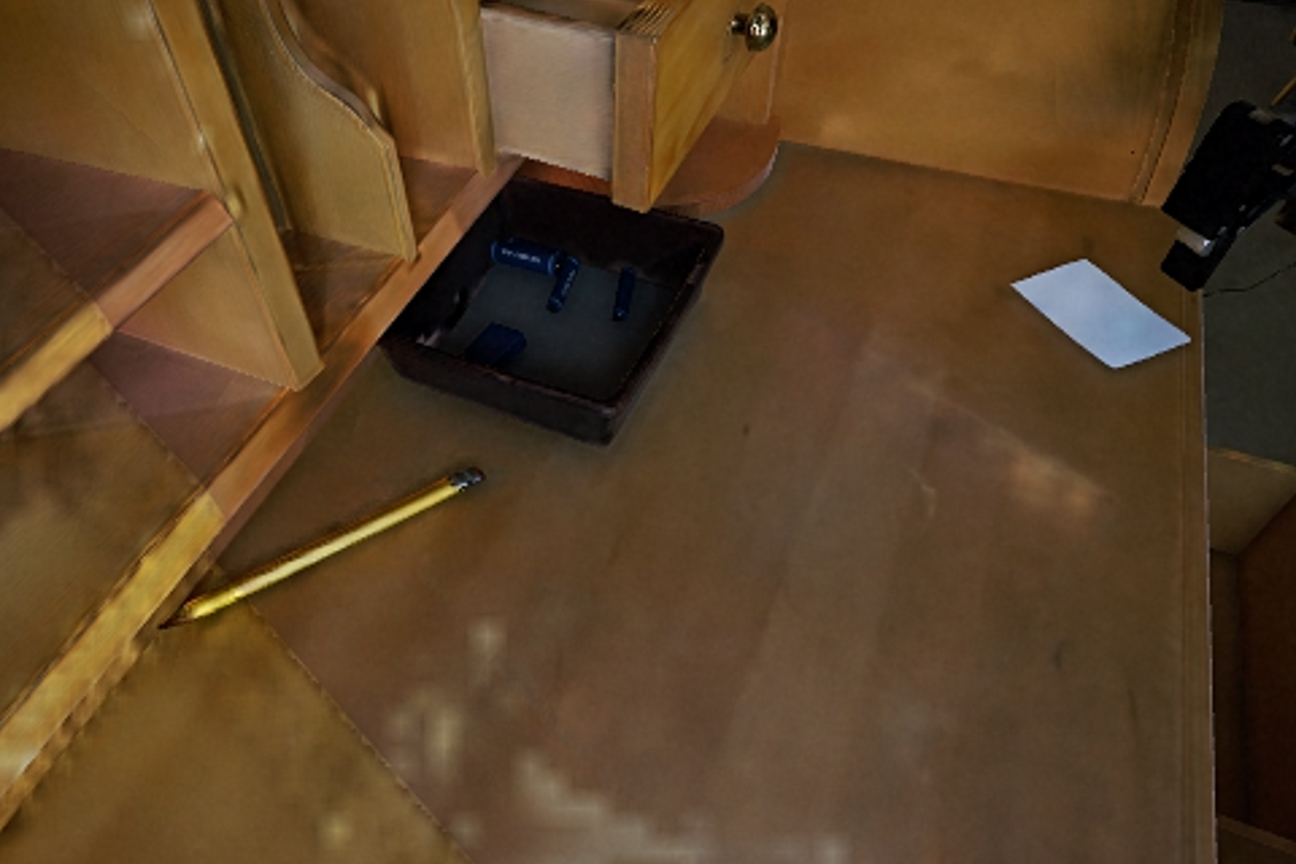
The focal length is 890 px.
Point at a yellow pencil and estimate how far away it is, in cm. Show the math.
Position in the image: (306, 560)
Edge pixels: (159, 627), (483, 470)
Apparent size = sqrt((483 - 159)^2 + (627 - 470)^2) = 360 px
Actual size ≈ 17.8 cm
Depth = focal length * actual size / apparent size = 890 * 17.8 / 360 = 44.0 cm
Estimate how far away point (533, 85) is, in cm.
38.1
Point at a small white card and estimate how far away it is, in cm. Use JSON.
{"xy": [1084, 301], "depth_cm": 55.6}
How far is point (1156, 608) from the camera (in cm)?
41.8
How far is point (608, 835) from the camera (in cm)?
36.4
